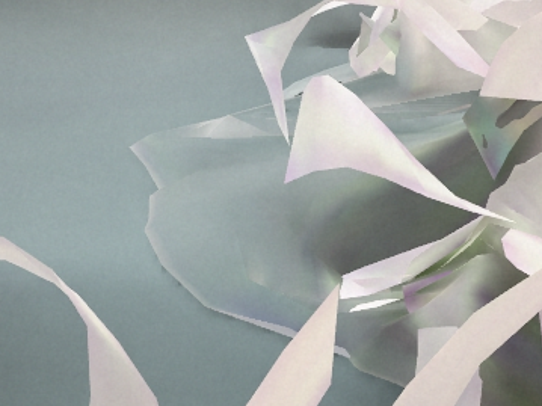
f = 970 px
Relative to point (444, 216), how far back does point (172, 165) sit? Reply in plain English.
It's 38 millimeters farther away.
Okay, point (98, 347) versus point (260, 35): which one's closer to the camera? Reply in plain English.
Point (98, 347).
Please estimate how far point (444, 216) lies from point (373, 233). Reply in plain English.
About 13 millimeters, straight-line.
